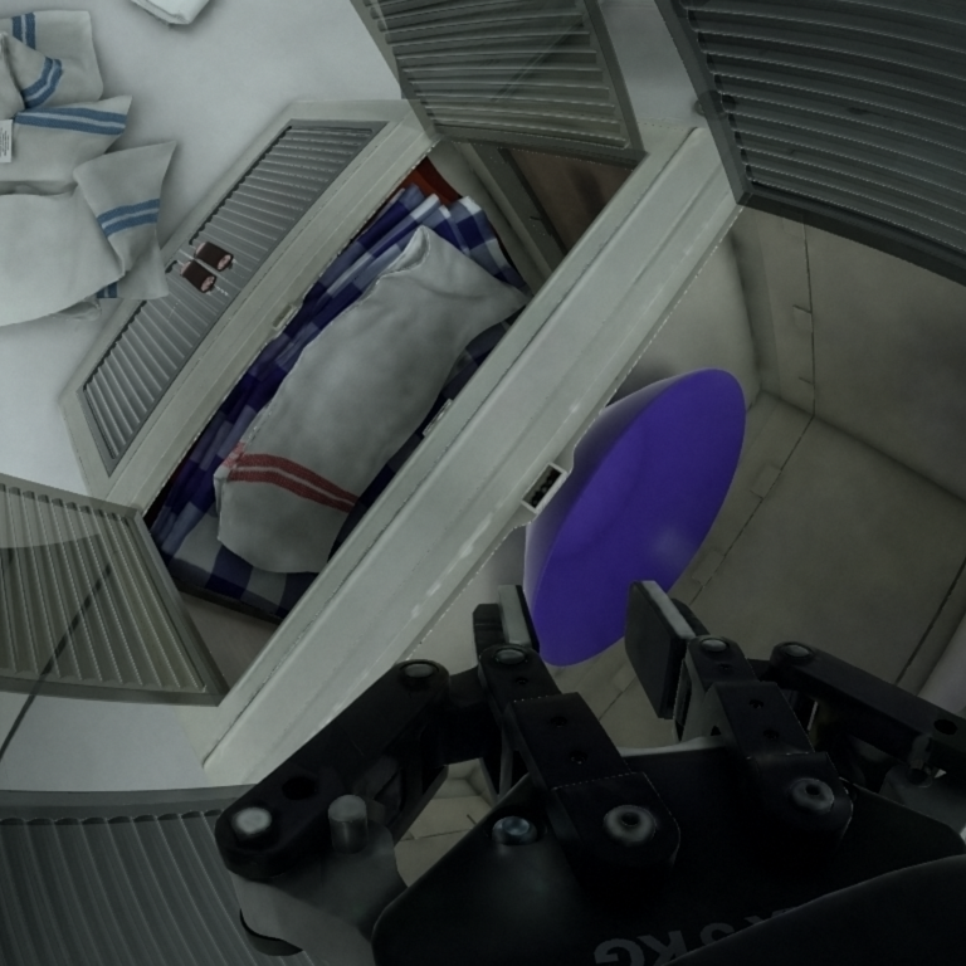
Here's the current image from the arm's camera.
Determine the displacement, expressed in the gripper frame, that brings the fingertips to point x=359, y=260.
Left 9.6 centimetres / up 14.1 centimetres / forward 32.3 centimetres.

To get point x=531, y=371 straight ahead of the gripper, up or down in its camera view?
Up.

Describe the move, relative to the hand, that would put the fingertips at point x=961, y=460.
Right 35.0 centimetres / up 1.6 centimetres / forward 18.4 centimetres.

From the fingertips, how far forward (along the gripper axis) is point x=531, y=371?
13.8 centimetres.

